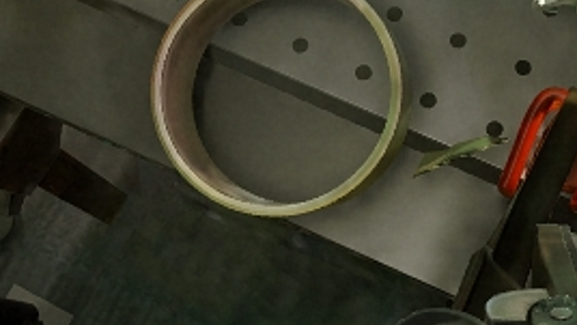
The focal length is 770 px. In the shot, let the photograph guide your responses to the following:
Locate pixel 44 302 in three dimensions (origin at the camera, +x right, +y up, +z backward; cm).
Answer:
(-34.0, -19.8, -118.0)

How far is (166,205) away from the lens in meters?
1.19

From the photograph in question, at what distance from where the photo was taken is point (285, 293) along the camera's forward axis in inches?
44.10

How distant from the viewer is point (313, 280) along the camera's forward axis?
44.00 inches

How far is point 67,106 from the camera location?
11.88 inches

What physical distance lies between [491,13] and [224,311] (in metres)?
0.91

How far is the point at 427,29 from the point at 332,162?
59mm

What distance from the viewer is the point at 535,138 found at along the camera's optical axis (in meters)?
0.25

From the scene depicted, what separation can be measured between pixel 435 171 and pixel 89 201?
0.26m

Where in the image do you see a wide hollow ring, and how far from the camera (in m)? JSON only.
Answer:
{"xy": [175, 82], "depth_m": 0.272}

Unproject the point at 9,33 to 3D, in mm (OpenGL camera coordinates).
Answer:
(-104, 50, -315)

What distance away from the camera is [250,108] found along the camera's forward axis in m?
0.29

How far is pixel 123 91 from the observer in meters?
0.30

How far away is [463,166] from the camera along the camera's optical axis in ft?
0.87
